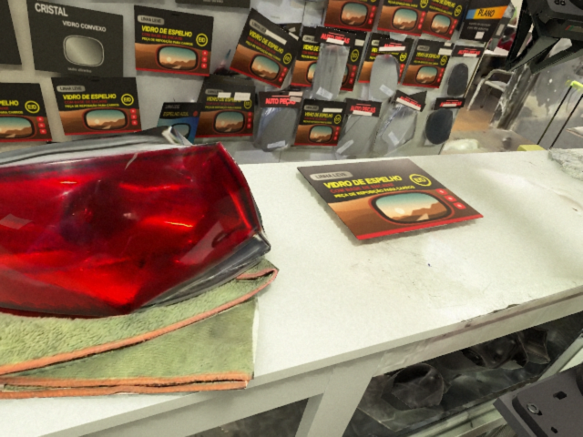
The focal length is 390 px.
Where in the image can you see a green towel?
(175, 352)

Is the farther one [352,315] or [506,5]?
[506,5]

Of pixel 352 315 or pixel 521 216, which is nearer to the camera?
pixel 352 315

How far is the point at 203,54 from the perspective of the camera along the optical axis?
131.1cm

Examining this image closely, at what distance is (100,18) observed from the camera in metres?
1.134

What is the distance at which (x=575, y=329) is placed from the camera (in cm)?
112.7

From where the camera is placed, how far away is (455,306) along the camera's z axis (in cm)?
46.1

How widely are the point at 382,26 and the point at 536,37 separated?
4.041ft

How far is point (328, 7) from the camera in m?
1.400

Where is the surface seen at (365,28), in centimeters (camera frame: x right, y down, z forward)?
(28.6, -73.3, 150.5)

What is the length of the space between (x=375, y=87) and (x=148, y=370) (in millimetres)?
1606

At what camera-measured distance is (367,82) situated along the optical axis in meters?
1.675

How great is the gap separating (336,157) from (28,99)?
1.208m

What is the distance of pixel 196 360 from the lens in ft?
1.099

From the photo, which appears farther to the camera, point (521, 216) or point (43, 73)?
point (43, 73)

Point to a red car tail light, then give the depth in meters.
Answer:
[108, 219], 0.312 meters

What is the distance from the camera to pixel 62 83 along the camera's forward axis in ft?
3.916

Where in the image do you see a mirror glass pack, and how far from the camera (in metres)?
(409, 203), 0.602 metres

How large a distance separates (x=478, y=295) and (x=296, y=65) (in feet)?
4.060

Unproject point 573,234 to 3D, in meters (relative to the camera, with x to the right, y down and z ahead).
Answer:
(0.469, 0.026, 0.649)
